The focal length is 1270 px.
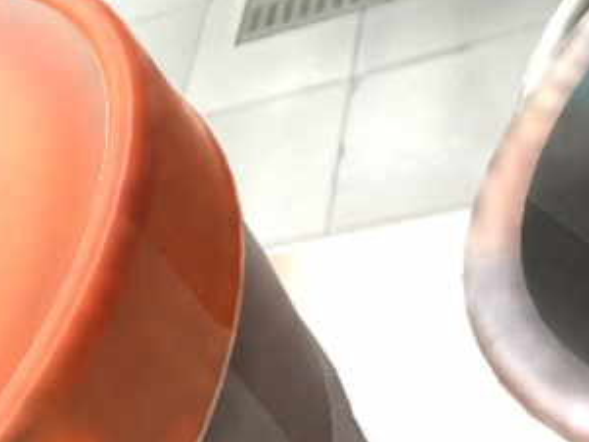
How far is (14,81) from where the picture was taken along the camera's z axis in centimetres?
17.9

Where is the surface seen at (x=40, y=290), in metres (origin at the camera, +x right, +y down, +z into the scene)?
(-0.029, 0.008, 0.145)

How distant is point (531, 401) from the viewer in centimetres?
11.4

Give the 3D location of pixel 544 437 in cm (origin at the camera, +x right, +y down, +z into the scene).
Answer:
(5.5, 4.8, 29.1)

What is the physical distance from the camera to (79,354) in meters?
0.136

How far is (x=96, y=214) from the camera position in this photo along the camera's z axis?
14.8cm

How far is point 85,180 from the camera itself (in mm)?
155

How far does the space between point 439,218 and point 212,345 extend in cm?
19.8

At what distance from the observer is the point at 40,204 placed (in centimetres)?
15.6

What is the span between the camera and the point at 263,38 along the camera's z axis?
203.1 centimetres

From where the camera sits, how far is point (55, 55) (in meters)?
0.179

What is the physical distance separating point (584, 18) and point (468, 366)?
0.451 feet

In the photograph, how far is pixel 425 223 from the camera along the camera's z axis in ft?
1.148

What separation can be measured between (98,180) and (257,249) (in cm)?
4.8

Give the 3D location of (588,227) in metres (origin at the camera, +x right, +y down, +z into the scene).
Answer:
(0.036, 0.001, 0.164)
